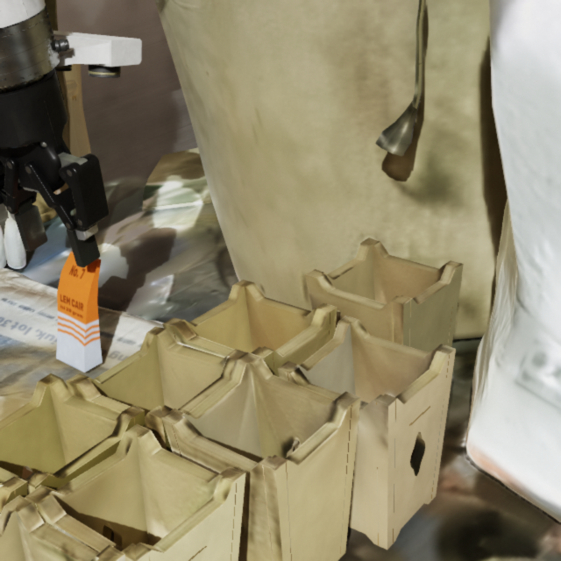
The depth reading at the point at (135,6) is 229 cm.
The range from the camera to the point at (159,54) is 193 cm.
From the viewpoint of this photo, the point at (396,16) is 78 cm away.
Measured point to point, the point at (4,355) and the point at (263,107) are 36 cm apart.
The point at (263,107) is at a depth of 87 cm.
